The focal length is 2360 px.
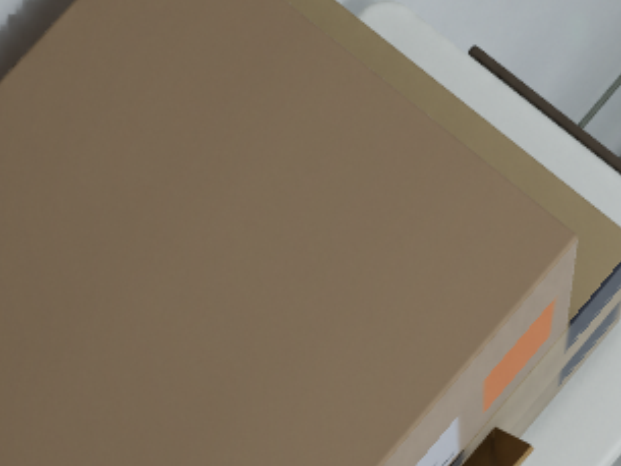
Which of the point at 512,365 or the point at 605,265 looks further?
the point at 605,265

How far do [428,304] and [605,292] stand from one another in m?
0.236

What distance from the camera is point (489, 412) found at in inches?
45.54

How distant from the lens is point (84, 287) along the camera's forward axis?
101.2 centimetres

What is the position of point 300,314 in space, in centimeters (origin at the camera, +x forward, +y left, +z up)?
(100.2, 0.4, -3.5)

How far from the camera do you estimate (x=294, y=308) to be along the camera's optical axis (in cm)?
100.3

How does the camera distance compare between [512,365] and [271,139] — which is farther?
[512,365]

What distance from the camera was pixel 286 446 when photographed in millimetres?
989

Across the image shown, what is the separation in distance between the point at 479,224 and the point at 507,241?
14 mm

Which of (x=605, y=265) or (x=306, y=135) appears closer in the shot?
(x=306, y=135)

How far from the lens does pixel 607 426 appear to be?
1.375 meters

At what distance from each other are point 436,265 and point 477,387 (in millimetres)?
83

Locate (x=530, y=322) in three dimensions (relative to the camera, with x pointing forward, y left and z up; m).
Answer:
(1.058, -0.099, -0.040)

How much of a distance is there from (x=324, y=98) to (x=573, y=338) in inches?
10.69

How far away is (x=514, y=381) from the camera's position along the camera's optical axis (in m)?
1.154

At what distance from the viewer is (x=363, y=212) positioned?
1.011m

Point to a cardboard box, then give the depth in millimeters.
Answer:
(135, 328), 1006 millimeters

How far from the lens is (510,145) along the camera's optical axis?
1210 millimetres
